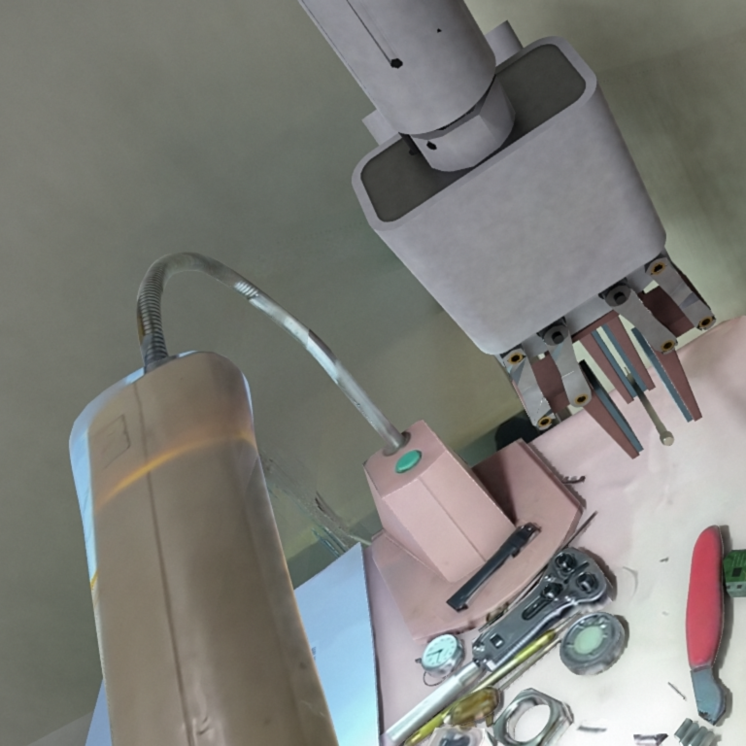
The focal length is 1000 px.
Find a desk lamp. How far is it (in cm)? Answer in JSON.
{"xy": [193, 636], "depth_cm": 27.1}
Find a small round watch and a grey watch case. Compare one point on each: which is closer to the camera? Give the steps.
Small round watch: pixel (432, 659), depth ~ 53.0 cm
Grey watch case: pixel (593, 648), depth ~ 47.1 cm
Compare the depths: 47.1 < 53.0
Answer: grey watch case
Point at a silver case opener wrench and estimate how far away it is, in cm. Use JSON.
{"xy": [575, 572], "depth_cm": 51.7}
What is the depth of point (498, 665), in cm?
50.6
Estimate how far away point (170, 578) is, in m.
0.292
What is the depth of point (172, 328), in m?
1.119
